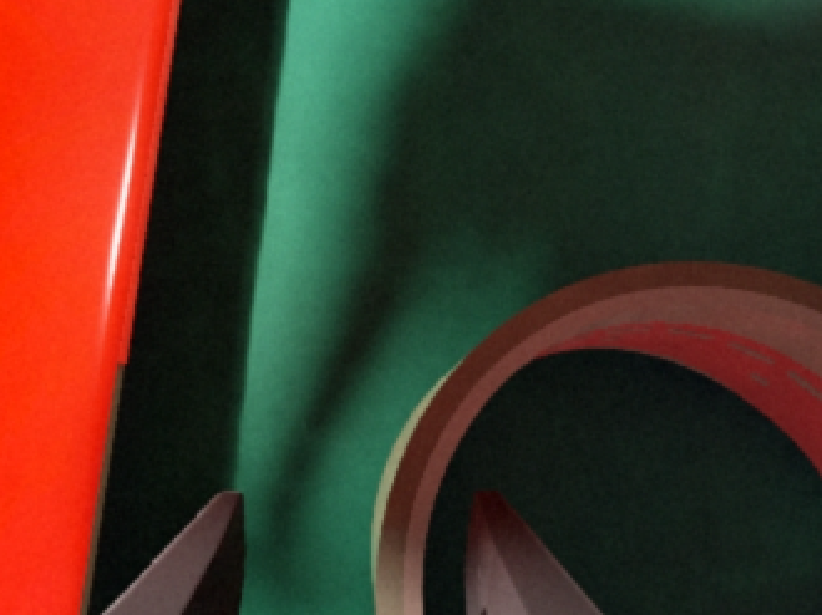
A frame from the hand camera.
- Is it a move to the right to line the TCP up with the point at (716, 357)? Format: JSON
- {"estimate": true}
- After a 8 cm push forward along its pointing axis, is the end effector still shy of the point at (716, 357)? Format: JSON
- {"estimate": false}
